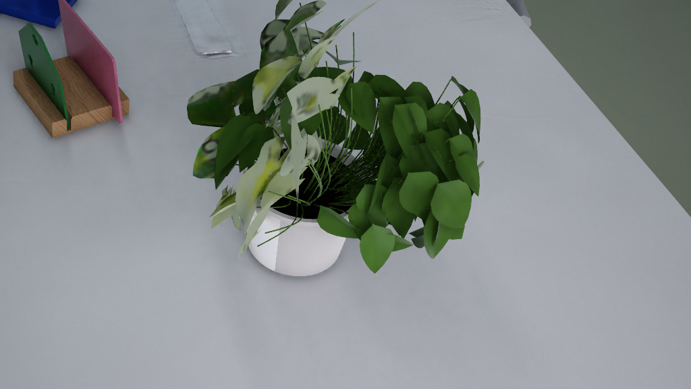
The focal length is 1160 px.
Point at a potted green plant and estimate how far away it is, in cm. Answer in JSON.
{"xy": [316, 192], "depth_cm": 150.6}
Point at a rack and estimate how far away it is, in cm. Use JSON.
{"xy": [90, 101], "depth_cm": 169.0}
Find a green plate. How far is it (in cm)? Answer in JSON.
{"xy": [45, 74], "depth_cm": 165.0}
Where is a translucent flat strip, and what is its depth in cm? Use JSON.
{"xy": [198, 28], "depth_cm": 190.6}
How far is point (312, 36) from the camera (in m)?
1.613
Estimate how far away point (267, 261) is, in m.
1.535
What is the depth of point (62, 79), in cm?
171.6
